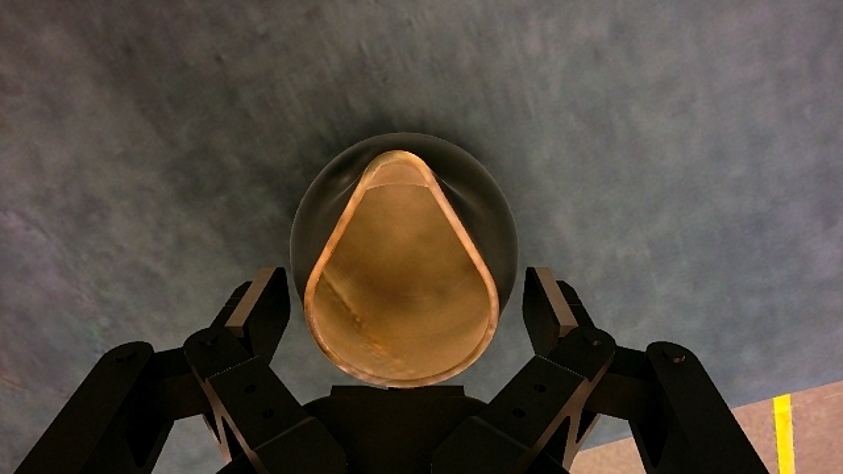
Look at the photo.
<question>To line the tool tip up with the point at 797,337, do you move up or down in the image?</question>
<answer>I'd say down.</answer>
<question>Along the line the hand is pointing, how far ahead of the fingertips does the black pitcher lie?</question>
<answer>0.039 meters from the fingertips.</answer>
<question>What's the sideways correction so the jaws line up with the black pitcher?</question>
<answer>0.004 meters left or so.</answer>
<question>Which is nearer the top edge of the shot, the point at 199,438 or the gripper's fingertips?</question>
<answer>The gripper's fingertips are nearer the top of the shot than the point at 199,438.</answer>
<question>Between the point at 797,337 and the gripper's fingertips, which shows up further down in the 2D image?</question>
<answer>In the 2D image, the point at 797,337 appears further down.</answer>
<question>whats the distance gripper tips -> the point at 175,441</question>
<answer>0.197 meters away.</answer>
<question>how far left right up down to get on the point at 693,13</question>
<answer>Adjust 0.107 meters right and 0.090 meters up.</answer>
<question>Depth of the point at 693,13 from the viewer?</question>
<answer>It's 0.171 meters away.</answer>
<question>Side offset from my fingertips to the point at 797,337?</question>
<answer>0.197 meters right to line up with the point at 797,337.</answer>
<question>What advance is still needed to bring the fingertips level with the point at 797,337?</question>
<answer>0.042 meters in the pointing direction.</answer>
